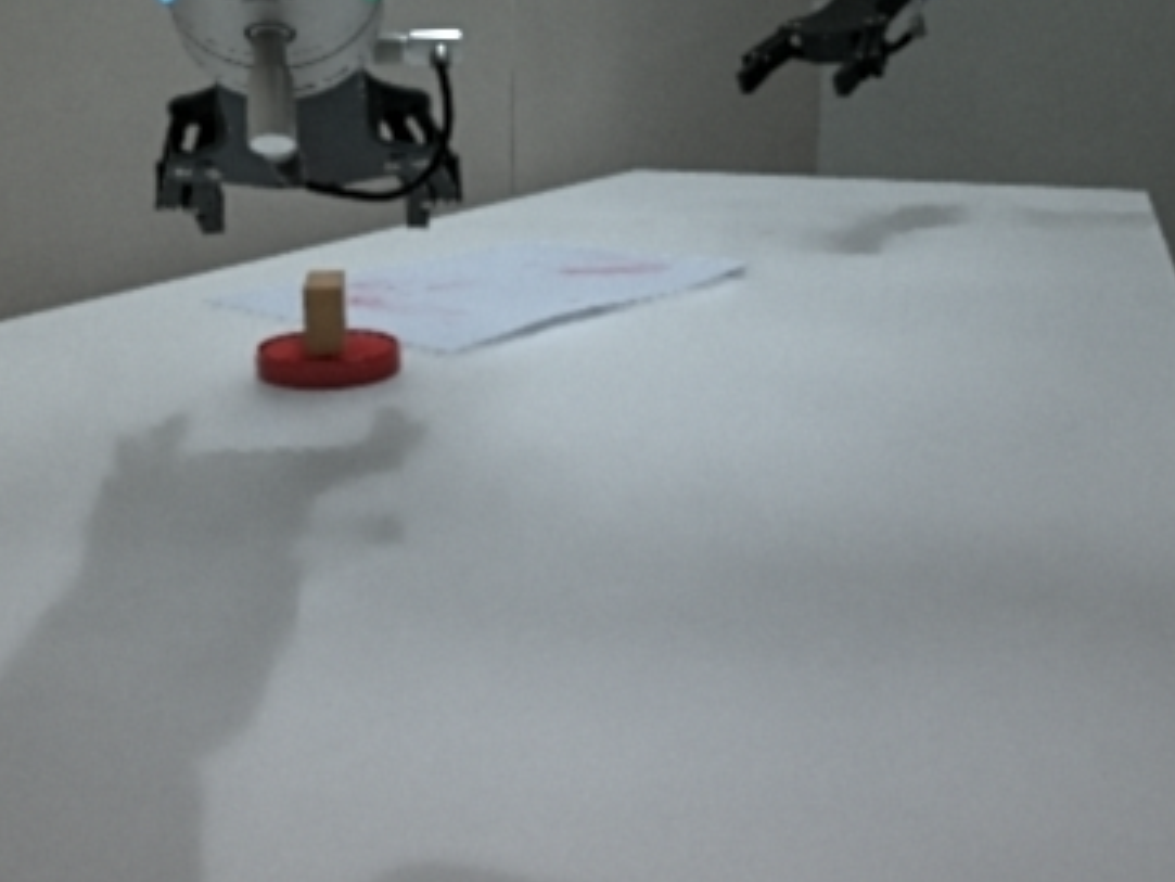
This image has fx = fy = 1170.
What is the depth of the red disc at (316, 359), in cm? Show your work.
Physical size ≈ 6.4 cm
Endpoints: (254, 359), (403, 359)
Apparent size = 403 − 254 = 149 px
Distance from the camera = focal length × physical size / apparent size = 1170 × 6.4 / 149 = 50.3 cm
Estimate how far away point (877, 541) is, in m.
0.341
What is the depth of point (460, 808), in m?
0.220
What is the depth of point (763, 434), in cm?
44.0
